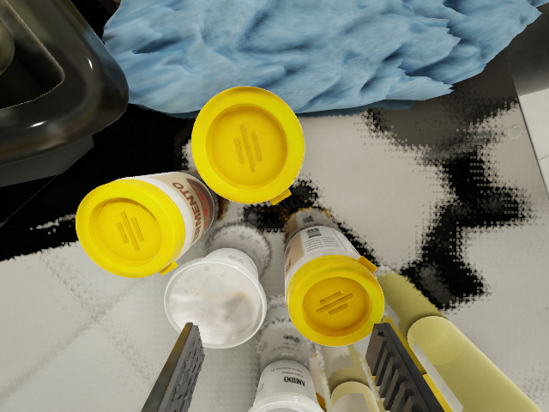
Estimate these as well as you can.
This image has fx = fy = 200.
[request] I'd like to know how much farther the spot at pixel x=47, y=226 is than the jar at x=318, y=239 from where the camera is.
(A) 19 mm
(B) 38 mm
[reply] B
[request] I'd like to know how much farther the spot at pixel x=485, y=249 is than the spot at pixel x=311, y=49 from where the camera is.
(A) 101 mm
(B) 68 mm
(C) 46 mm
(D) 149 mm
[reply] C
[request] I'd like to know how much farther the spot at pixel x=481, y=308 is than the pale yellow bottle at x=473, y=393 from where the camera is.
(A) 52 mm
(B) 37 mm
(C) 26 mm
(D) 74 mm
[reply] A
[request] I'd like to know how much farther the spot at pixel x=441, y=99 is than the spot at pixel x=328, y=54 from where the camera is.
(A) 13 mm
(B) 24 mm
[reply] B
[request] What distance is there between the spot at pixel x=485, y=249 and the jar at x=318, y=239?
(A) 683 mm
(B) 316 mm
(C) 1478 mm
(D) 146 mm
[reply] D
